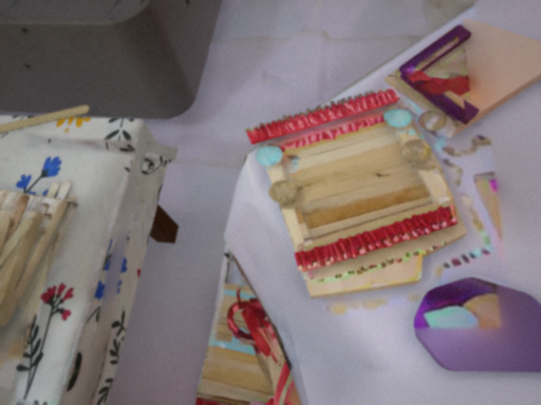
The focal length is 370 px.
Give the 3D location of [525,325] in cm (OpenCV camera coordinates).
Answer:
(15.9, 7.7, 23.2)

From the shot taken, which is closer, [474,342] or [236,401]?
[474,342]

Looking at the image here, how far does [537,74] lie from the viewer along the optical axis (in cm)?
30.1

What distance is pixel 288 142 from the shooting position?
0.986 feet

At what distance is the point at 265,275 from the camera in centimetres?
28.6

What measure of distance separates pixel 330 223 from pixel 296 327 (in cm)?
7.6

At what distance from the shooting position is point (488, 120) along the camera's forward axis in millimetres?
304

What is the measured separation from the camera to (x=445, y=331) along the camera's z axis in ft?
0.774

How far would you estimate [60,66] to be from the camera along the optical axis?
1.737 feet

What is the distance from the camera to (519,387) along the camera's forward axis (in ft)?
0.741

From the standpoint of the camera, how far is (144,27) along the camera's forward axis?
0.467 meters

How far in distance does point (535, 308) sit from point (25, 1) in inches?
25.03

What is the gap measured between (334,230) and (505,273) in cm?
11.9

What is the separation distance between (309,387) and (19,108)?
67.5 cm

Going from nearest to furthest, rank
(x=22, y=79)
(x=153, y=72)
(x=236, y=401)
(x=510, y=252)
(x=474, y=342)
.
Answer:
(x=474, y=342) → (x=510, y=252) → (x=236, y=401) → (x=153, y=72) → (x=22, y=79)

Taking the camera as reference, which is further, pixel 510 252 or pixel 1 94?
pixel 1 94

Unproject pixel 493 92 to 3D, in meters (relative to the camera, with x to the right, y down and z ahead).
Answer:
(0.179, -0.088, 0.298)
